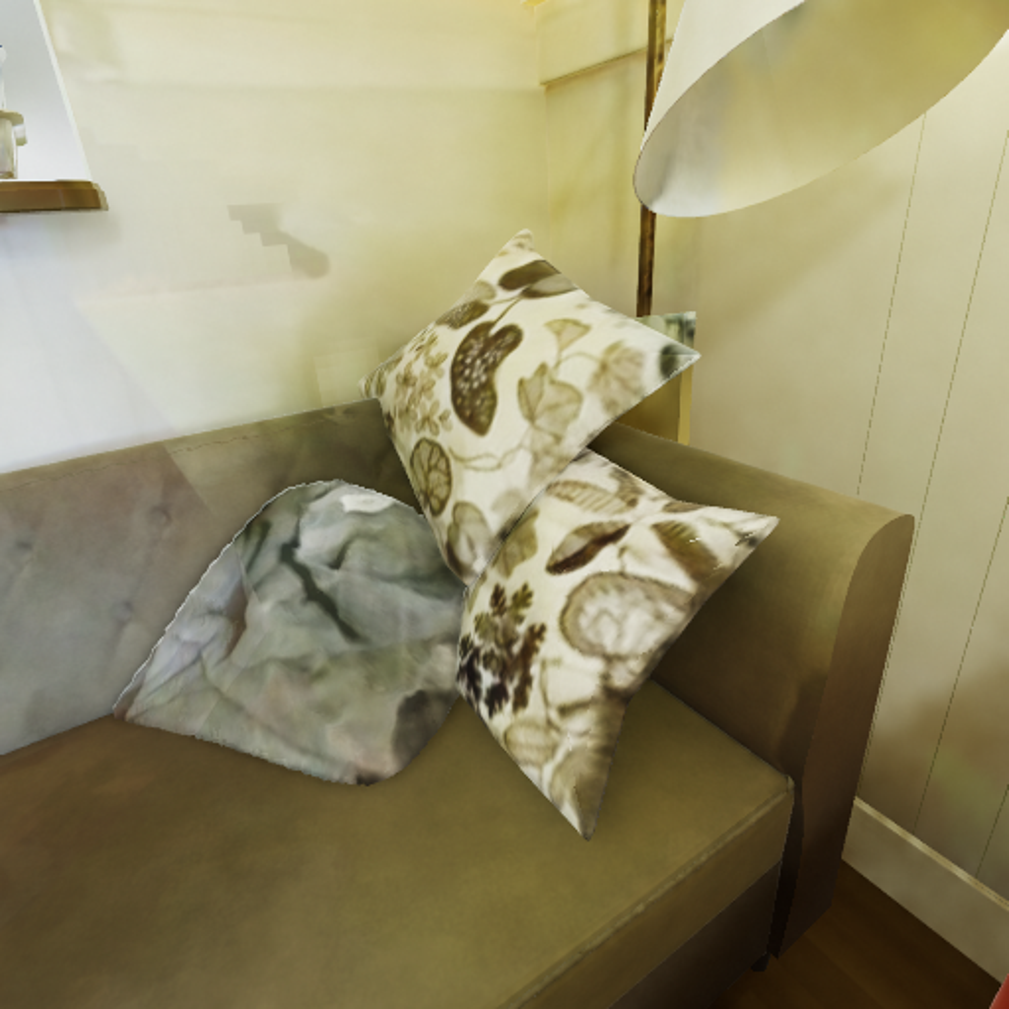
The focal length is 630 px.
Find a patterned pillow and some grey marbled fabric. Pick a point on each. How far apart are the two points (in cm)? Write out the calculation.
Patterned pillow: pixel (580, 669), depth ~ 64.1 cm
Grey marbled fabric: pixel (349, 584), depth ~ 84.5 cm
Difference across the image ~ 28.9 cm
Depth difference = 84.5 - 64.1 = 20.4 cm
Total distance = sqrt(difference across the image**2 + depth difference**2) = sqrt(28.9**2 + 20.4**2) = 35.4 cm
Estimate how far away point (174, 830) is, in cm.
63.9
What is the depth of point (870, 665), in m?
0.652
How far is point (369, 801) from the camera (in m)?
0.655
